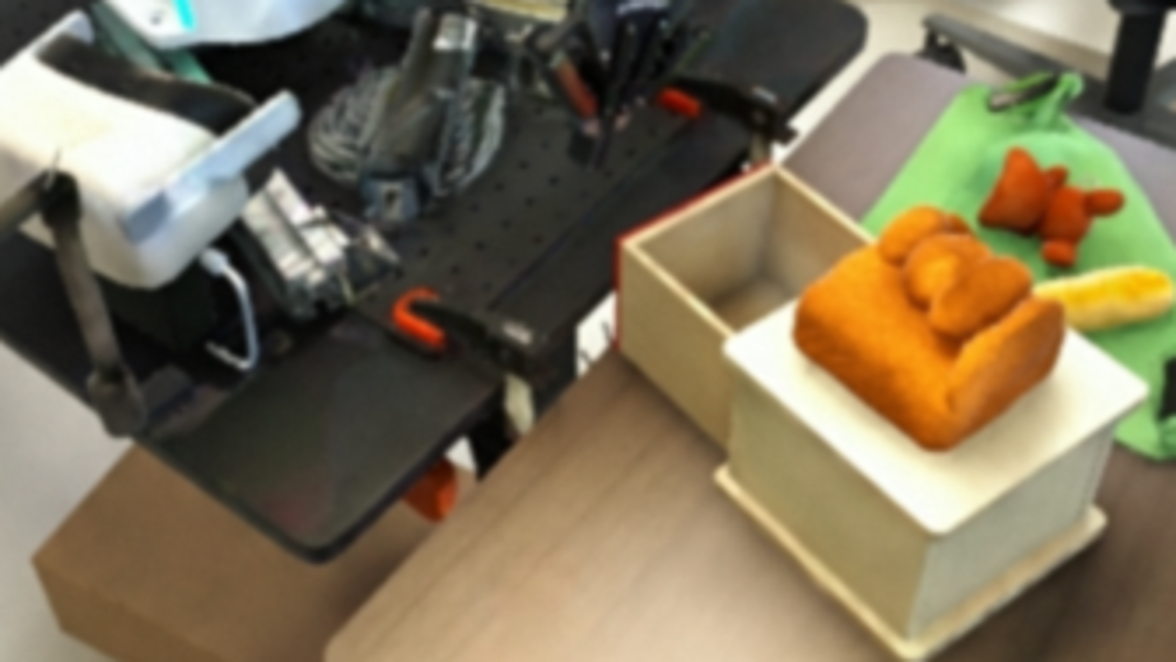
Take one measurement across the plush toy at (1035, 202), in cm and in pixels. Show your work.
Physical span ≈ 6.5 cm
Edge pixels: (994, 182), (1091, 231)
Span in pixels = sqrt((1091 - 994)^2 + (231 - 182)^2) = 109 px
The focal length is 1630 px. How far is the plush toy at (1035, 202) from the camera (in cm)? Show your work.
Depth = focal length * physical span / span in pixels = 1630 * 6.5 / 109 = 97.2 cm
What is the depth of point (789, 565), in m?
0.862
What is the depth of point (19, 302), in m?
1.029
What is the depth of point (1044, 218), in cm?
100.2
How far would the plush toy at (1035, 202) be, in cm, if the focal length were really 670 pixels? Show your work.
Depth = focal length * physical span / span in pixels = 670 * 6.5 / 109 = 40.0 cm
